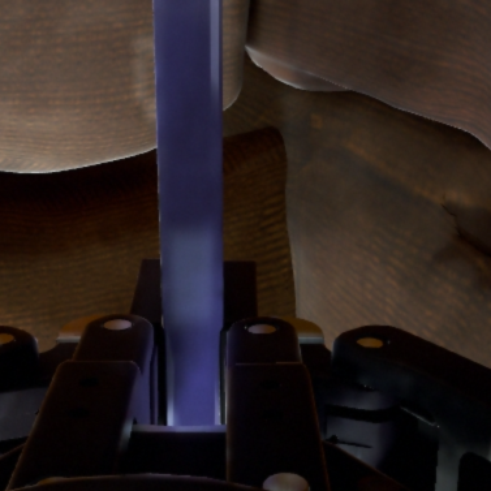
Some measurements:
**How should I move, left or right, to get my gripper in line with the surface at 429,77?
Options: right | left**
right

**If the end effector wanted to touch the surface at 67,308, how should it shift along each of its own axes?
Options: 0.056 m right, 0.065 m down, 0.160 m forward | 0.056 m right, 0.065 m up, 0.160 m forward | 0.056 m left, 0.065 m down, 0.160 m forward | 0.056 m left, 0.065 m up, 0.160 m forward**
0.056 m left, 0.065 m down, 0.160 m forward

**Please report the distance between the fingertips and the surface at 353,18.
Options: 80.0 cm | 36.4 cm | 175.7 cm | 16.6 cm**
16.6 cm

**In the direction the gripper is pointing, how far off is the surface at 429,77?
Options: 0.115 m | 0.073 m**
0.115 m

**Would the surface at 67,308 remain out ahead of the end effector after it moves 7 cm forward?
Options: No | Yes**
Yes

